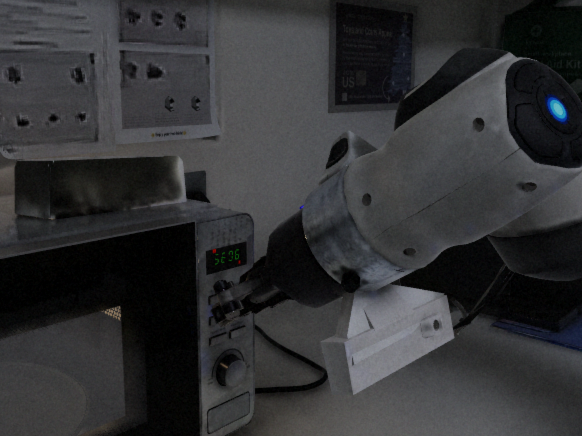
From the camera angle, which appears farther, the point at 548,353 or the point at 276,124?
the point at 276,124

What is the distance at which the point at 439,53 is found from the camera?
151.1 centimetres

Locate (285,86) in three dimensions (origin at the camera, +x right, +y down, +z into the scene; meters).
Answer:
(-0.011, -0.239, 1.117)

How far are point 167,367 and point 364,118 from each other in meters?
0.852

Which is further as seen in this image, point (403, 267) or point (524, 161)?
point (403, 267)

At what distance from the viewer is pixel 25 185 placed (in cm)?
59.1

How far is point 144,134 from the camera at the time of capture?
90.0 centimetres

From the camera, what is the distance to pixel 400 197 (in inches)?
15.05

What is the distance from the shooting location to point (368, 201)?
0.408 m

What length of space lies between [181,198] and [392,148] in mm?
346

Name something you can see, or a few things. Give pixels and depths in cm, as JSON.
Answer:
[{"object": "power cable", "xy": [312, 363], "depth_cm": 86.2}, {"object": "small dark box", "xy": [102, 187], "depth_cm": 61.9}]

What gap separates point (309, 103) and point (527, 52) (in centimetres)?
67.4

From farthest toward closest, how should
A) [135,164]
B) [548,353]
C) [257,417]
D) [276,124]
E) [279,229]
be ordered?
1. [276,124]
2. [548,353]
3. [257,417]
4. [135,164]
5. [279,229]

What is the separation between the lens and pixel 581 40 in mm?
1459

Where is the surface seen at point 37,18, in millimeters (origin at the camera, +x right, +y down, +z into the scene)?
(-320, -252, 753)

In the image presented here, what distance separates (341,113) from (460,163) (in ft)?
3.010

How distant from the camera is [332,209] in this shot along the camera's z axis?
422mm

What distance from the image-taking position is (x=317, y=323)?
3.363ft
